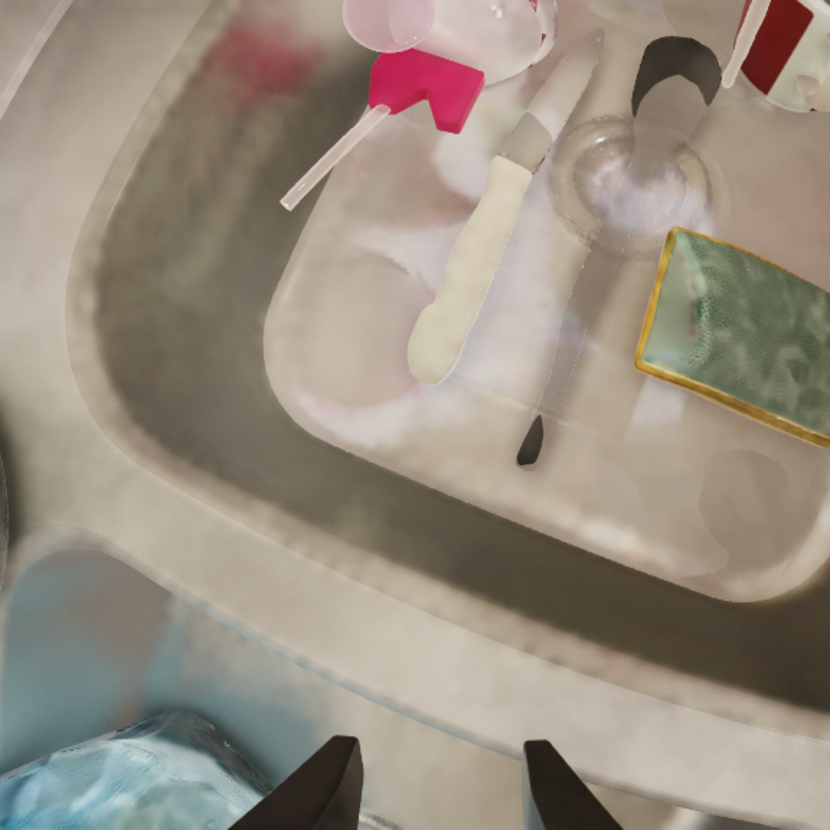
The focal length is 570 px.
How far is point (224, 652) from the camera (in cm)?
27.7
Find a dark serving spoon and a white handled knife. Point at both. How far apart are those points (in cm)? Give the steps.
Dark serving spoon: pixel (670, 56), depth ~ 26.2 cm
White handled knife: pixel (528, 147), depth ~ 26.7 cm
Gap across the image ~ 10.4 cm
Depth gap = 26.7 - 26.2 = 0.5 cm
Straight-line distance = sqrt(gap across the image**2 + depth gap**2) = sqrt(10.4**2 + 0.5**2) = 10.4 cm
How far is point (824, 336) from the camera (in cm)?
23.3
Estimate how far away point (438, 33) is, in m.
0.22
